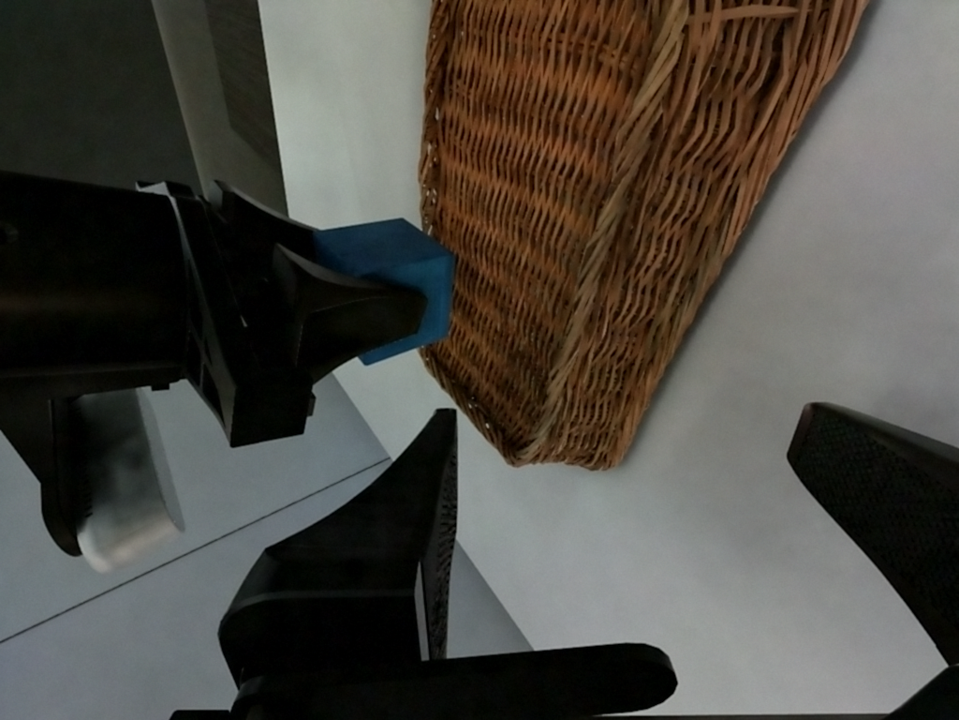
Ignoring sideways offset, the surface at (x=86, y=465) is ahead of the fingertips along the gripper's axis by two centimetres.
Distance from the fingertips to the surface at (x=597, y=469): seventeen centimetres.
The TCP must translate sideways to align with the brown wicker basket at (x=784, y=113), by seven centimetres to the right.
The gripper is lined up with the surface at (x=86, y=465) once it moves nineteen centimetres to the left and three centimetres down.
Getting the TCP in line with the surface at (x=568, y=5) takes one centimetre to the left and thirteen centimetres up.
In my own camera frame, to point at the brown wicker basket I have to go up.
